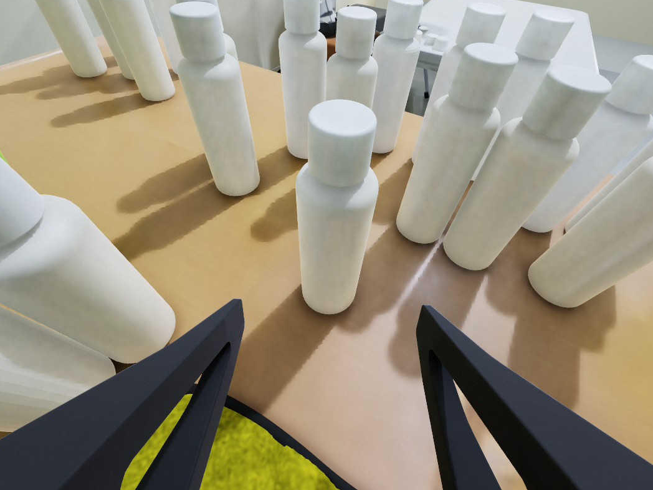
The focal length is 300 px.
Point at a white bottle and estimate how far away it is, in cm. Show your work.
Pixel: (149, 65)
Endpoints: (112, 30), (148, 14)
Apparent size = sqrt((148 - 112)^2 + (30 - 14)^2) = 39 px
True size: about 3.8 cm
Depth = focal length * true size / apparent size = 300 * 3.8 / 39 = 29.2 cm
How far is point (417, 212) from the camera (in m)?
0.212
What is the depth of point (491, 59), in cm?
13.9
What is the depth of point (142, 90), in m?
0.342
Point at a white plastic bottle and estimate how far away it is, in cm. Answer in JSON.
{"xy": [329, 219], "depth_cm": 12.1}
